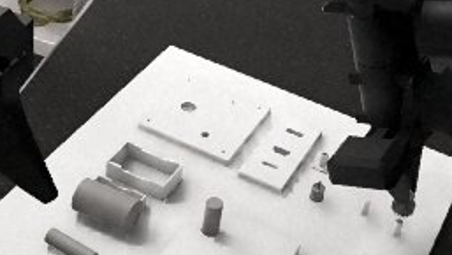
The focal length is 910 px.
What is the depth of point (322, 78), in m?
1.111
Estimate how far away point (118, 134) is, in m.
0.960
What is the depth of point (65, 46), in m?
1.078
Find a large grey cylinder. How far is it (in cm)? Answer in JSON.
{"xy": [87, 203], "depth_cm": 83.8}
